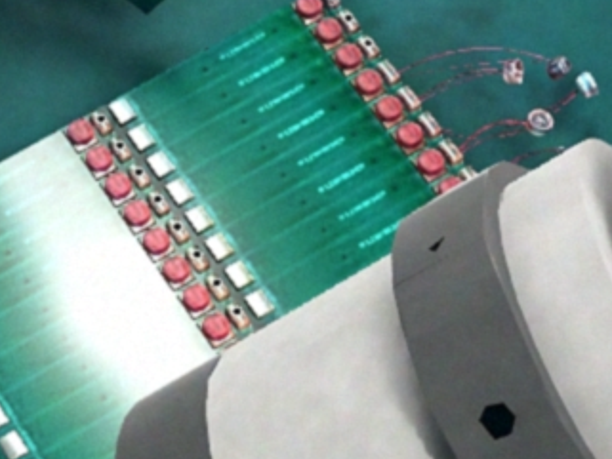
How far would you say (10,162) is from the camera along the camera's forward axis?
65.3cm

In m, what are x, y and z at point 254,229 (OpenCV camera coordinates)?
(-0.015, 0.000, 0.642)

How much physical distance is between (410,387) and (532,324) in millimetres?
17

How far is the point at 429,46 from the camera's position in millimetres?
678

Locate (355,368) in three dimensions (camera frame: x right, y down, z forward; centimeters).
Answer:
(0.6, 1.7, 26.5)

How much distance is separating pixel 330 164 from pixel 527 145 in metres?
0.06

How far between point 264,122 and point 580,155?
1.292ft

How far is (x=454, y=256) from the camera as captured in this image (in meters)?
0.26

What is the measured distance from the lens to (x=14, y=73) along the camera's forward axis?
26.50 inches

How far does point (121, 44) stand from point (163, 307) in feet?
0.31

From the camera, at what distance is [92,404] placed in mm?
615

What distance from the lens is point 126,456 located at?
0.28m

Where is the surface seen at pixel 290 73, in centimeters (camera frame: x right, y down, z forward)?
(-0.5, -4.8, 66.7)

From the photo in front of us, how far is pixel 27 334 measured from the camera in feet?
2.05

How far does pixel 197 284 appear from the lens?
62.9 cm

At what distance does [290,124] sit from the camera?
65.8cm
